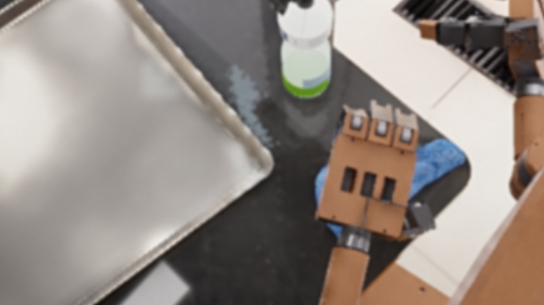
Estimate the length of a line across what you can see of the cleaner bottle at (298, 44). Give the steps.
Physical span ≈ 7.1 cm
Opposite edges: (283, 44), (328, 44)
Apparent span = 328 - 283 = 45 px
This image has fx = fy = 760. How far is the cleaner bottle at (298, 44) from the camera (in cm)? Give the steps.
Distance from the camera = focal length × physical span / apparent span = 760 × 7.1 / 45 = 119.9 cm
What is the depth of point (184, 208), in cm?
125.6
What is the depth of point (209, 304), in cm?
119.4
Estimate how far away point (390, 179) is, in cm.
107.5
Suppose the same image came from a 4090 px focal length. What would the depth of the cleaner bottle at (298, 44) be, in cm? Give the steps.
Distance from the camera = focal length × physical span / apparent span = 4090 × 7.1 / 45 = 645.3 cm
